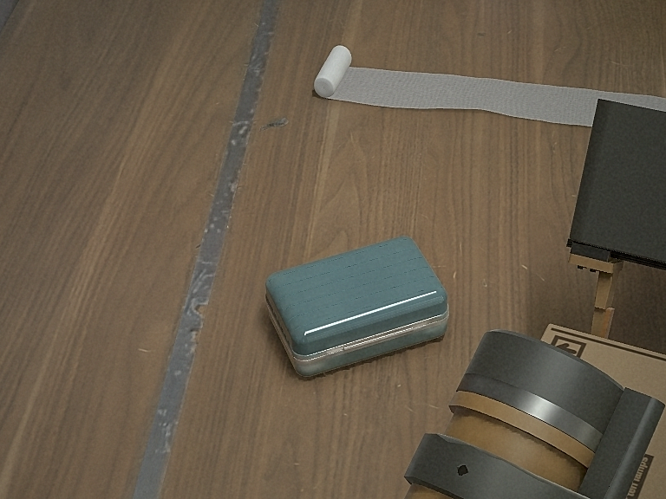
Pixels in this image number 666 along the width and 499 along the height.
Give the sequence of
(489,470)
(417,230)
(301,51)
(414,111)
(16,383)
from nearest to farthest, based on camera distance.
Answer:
(489,470), (16,383), (417,230), (414,111), (301,51)

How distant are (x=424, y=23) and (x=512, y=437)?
91.4 cm

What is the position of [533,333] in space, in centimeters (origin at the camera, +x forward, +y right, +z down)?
(96.8, 14.4, 6.0)

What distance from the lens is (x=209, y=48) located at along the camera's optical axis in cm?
127.1

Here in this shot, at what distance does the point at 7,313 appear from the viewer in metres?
1.01

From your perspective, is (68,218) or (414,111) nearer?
(68,218)

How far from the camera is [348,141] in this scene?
115.0 centimetres

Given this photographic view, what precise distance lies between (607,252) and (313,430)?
23.5 cm

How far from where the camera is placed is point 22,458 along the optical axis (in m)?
0.91

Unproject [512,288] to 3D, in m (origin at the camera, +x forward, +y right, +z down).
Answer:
(1.004, 0.133, 0.029)

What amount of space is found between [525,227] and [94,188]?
35.8 cm

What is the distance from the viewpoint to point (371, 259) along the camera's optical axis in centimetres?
96.8

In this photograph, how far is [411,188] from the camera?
109.8 centimetres

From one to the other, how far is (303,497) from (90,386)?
0.607 feet

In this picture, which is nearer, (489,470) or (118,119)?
(489,470)

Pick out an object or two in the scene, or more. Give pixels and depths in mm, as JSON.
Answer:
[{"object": "blue case", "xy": [359, 299], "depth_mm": 937}, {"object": "white bandage", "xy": [522, 103], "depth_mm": 1174}]

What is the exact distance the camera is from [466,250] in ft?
3.40

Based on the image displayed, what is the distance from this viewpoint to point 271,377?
950 mm
